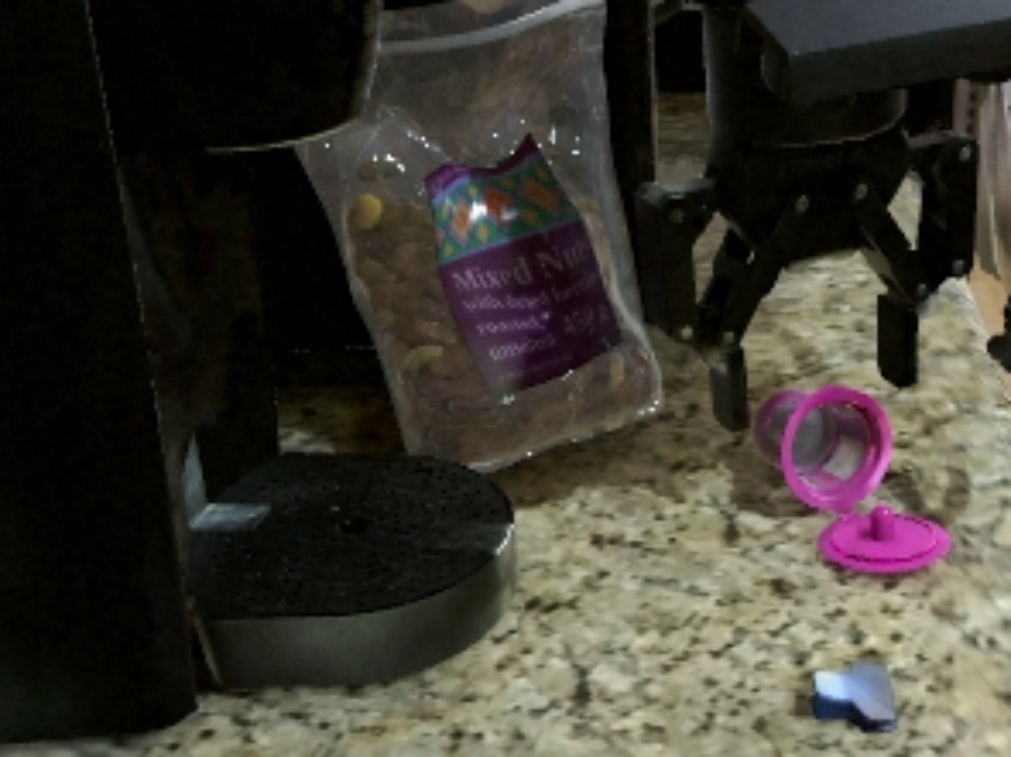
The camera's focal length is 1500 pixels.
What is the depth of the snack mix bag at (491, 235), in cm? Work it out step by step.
Real size ≈ 19.0 cm
Endpoints: (431, 6), (547, 448)
Size in the image = √((547 - 431)² + (448 - 6)²) = 457 px
Depth = focal length · real size / size in the image = 1500 · 19.0 / 457 = 62.4 cm
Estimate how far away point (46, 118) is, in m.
0.40
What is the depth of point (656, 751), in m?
0.50
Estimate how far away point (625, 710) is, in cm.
52.3
